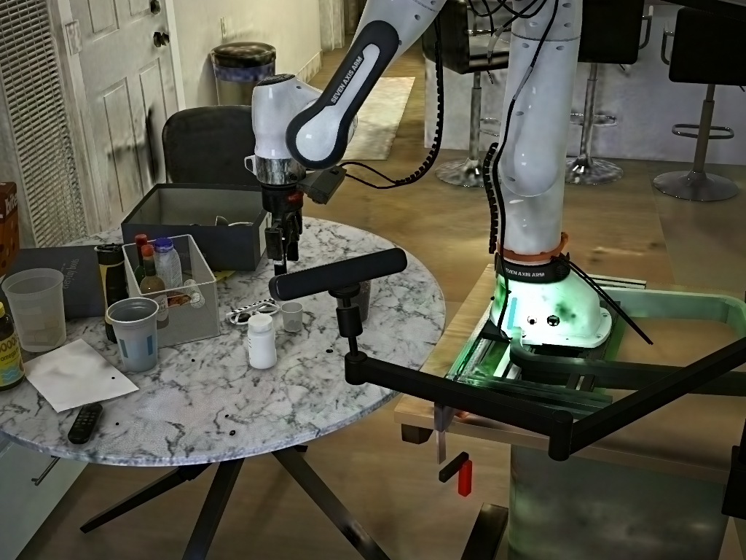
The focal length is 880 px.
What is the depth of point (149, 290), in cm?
177.6
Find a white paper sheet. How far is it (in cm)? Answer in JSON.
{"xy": [84, 374], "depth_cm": 167.7}
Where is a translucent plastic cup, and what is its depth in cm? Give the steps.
Pixel: (37, 294)
Edge pixels: (28, 269), (54, 348)
Size in the image = √((54 − 28)² + (348 − 269)²) = 83 px
Real size ≈ 16.9 cm
Distance = focal length × real size ÷ size in the image = 880 × 16.9 ÷ 83 = 179.2 cm
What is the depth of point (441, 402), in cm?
102.8
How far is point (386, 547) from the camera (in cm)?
225.9
